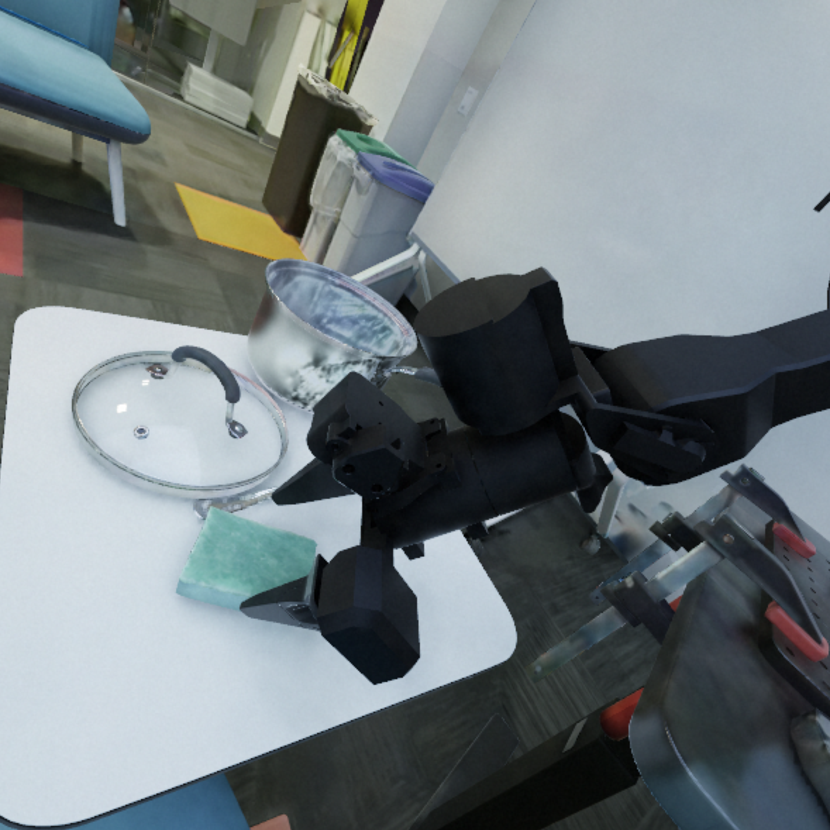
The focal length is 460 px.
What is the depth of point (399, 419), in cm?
26.5
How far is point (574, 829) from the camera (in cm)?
94.5
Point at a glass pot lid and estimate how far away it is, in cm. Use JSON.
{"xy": [236, 424], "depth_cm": 38.3}
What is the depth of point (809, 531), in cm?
61.4
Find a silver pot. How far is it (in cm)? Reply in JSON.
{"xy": [288, 345], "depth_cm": 44.6}
